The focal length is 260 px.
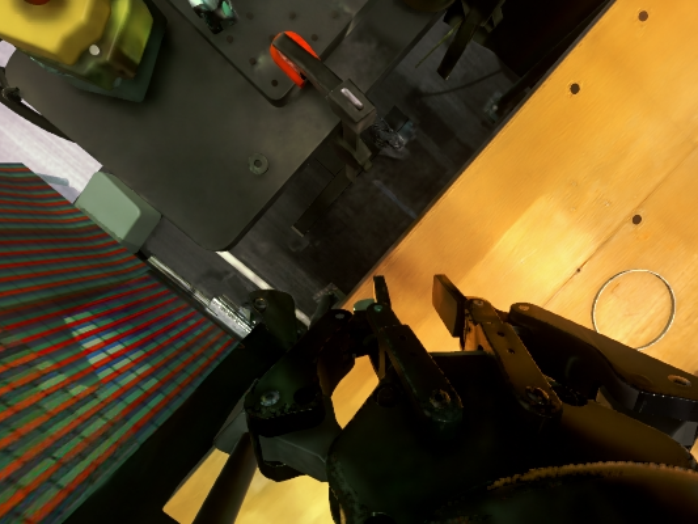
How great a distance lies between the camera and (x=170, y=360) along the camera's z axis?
0.718 meters

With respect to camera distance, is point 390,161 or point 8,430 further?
point 390,161

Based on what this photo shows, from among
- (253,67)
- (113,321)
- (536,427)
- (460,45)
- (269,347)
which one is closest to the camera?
(536,427)

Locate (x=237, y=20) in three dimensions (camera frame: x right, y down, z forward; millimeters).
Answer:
(-92, -203, 220)

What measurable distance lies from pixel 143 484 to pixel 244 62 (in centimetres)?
60.8

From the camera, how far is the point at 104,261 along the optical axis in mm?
831

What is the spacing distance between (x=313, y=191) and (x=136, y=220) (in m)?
0.651

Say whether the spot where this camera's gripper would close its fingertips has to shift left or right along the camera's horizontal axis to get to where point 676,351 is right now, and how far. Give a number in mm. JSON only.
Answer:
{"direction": "right", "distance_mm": 283}

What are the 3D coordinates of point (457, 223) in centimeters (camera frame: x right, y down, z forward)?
(10.1, -3.6, 23.4)

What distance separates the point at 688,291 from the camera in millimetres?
238

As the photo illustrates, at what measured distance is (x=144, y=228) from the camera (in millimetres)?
1026

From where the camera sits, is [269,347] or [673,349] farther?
[269,347]

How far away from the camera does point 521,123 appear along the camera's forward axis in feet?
0.736

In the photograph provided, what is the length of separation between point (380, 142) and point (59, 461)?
1.092 metres

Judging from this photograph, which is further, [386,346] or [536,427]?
[386,346]

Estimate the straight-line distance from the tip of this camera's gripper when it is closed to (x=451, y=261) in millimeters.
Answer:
92

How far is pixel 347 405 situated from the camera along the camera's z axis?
0.253 m

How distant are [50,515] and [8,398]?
0.681 feet

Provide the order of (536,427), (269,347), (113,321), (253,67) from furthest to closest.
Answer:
1. (269,347)
2. (113,321)
3. (253,67)
4. (536,427)

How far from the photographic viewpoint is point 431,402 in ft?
0.218

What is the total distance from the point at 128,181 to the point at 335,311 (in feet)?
0.840

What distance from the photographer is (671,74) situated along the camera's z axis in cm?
21.9

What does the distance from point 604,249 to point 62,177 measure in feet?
5.448

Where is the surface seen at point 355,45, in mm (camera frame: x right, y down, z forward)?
(7, -196, 234)

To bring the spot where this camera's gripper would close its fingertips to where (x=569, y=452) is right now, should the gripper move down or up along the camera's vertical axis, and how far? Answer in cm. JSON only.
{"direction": "down", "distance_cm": 2.7}

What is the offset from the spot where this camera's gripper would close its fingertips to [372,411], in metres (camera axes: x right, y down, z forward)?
(-0.032, 0.025, -0.094)

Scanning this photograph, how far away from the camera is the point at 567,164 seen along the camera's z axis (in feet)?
0.747
